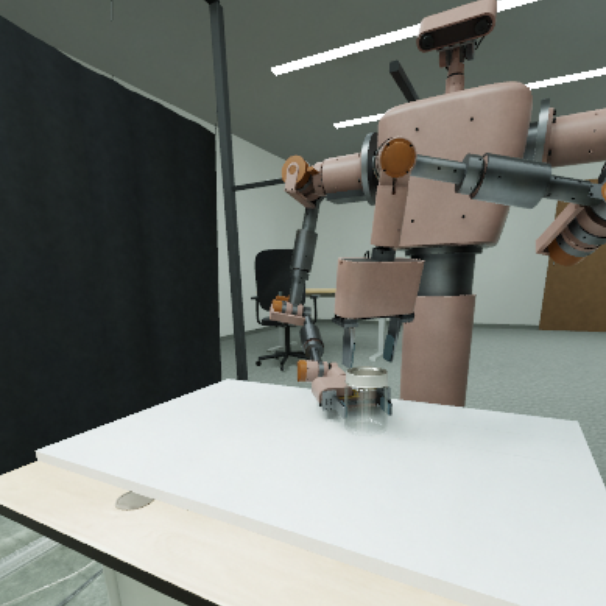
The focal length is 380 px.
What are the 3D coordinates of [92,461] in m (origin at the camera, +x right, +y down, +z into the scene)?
(-0.324, 0.257, 0.544)

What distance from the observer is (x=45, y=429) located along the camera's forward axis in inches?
53.56

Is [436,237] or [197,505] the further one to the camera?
[436,237]

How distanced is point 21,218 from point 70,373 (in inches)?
21.76

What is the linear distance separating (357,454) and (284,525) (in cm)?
20.4

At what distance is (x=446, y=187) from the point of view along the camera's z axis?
3.035 feet

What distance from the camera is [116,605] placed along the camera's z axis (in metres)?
0.61

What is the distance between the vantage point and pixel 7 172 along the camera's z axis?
1.33 meters

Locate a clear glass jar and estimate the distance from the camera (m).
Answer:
(374, 416), 0.614 m

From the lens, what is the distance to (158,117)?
6.023ft

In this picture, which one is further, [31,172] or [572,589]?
[31,172]

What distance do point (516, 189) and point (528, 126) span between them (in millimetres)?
411

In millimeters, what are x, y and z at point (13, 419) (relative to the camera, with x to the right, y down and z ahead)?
(-1005, 438, 1264)

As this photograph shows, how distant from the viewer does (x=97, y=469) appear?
51.8 centimetres

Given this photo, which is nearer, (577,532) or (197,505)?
(577,532)

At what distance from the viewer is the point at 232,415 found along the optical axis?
29.15 inches

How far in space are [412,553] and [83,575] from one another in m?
1.20

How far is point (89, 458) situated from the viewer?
1.822ft
